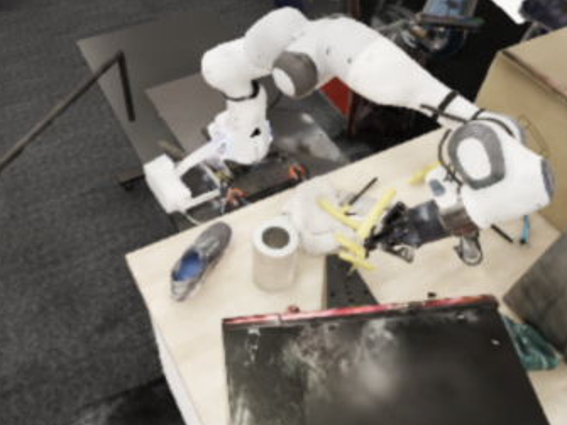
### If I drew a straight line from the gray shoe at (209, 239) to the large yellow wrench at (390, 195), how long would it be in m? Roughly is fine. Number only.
0.5

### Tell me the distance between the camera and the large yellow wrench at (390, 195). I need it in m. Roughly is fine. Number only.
1.0

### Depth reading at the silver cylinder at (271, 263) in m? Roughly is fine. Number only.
1.2

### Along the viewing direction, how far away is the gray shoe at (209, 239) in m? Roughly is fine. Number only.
1.3

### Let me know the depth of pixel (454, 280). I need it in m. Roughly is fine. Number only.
1.3

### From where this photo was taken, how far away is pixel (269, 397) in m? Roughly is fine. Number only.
0.8

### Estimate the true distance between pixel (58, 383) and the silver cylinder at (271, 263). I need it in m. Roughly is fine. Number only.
1.2

